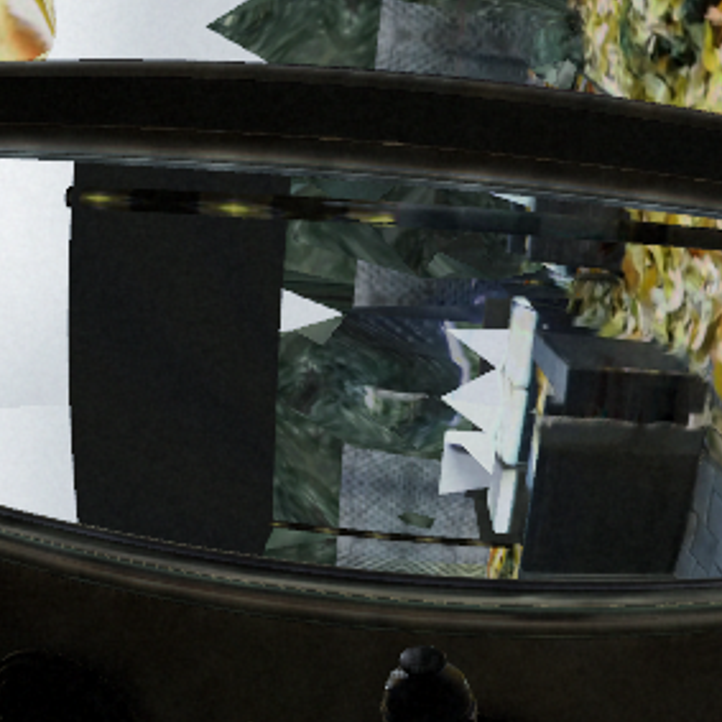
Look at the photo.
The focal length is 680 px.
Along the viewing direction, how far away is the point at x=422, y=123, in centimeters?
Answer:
16.2cm, roughly.
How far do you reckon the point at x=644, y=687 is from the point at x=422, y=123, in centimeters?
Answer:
Roughly 19.2cm.
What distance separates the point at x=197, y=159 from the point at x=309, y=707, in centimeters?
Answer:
About 17.5cm.
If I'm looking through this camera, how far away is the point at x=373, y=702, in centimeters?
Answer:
I'd say 20.6cm.
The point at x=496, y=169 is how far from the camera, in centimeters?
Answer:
Roughly 16.7cm from the viewpoint.
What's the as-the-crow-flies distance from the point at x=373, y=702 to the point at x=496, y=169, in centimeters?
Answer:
My estimate is 16.9cm.
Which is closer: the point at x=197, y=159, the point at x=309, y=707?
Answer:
The point at x=197, y=159 is closer to the camera.
